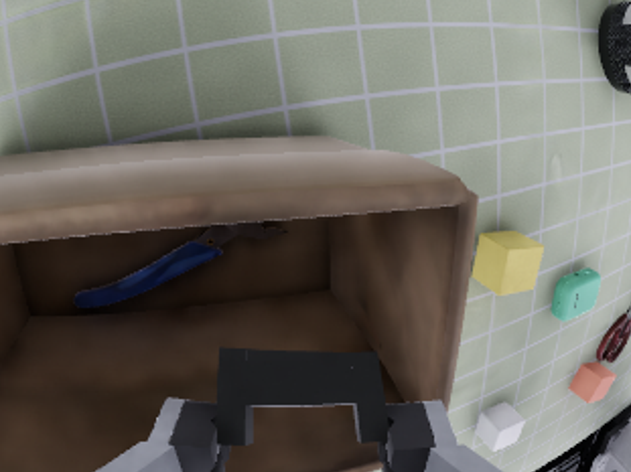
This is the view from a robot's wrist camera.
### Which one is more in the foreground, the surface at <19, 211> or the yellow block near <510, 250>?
surface at <19, 211>

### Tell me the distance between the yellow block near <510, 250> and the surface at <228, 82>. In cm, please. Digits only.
19.7

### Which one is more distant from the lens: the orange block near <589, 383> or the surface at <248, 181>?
orange block near <589, 383>

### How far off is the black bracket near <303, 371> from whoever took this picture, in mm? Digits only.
95

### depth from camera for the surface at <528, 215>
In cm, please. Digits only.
28.8

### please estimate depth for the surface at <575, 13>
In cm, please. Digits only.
24.2

